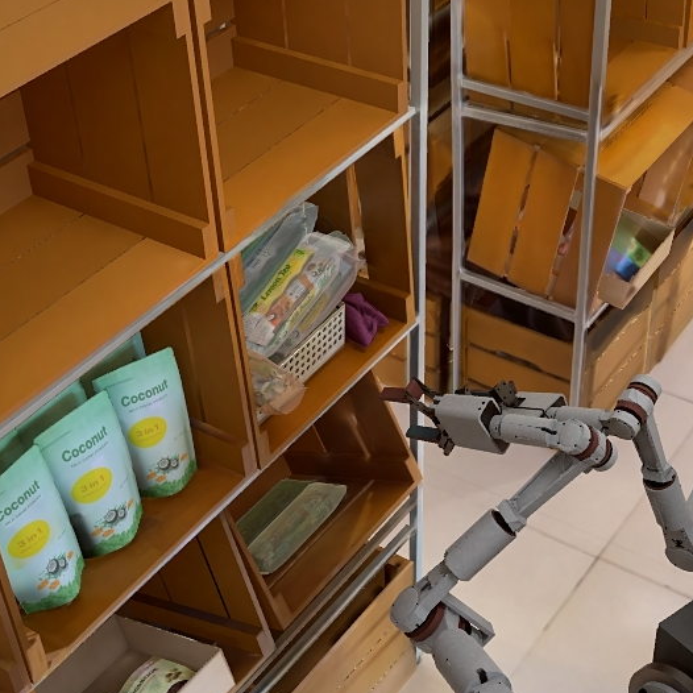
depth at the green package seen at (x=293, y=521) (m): 2.79
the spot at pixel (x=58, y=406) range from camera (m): 2.13
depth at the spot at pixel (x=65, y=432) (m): 2.07
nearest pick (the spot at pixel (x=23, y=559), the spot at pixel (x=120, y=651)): spot at pixel (x=23, y=559)
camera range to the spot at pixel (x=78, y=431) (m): 2.09
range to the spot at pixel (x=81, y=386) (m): 2.16
